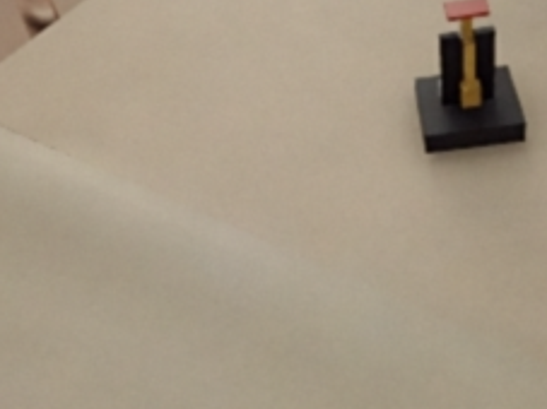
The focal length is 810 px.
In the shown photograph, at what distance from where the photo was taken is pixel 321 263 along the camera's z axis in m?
0.433

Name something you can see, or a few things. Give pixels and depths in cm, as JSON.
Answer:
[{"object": "red-topped toy", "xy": [473, 90], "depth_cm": 46.0}]

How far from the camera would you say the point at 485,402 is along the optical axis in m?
0.355

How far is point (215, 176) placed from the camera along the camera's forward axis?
499 mm

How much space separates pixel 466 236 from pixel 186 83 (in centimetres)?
24.3

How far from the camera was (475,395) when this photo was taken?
0.358 m

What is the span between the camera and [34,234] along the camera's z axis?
0.484 metres

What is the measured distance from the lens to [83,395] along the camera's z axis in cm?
39.9

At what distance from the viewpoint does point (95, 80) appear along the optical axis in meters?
0.602

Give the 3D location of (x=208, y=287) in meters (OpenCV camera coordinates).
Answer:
(-0.035, 0.044, 0.428)

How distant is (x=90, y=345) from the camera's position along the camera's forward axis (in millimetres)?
420

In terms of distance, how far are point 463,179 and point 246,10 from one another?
253 millimetres

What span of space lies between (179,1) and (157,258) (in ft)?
0.949

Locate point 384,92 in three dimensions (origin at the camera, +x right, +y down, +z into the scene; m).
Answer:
(0.070, -0.071, 0.527)
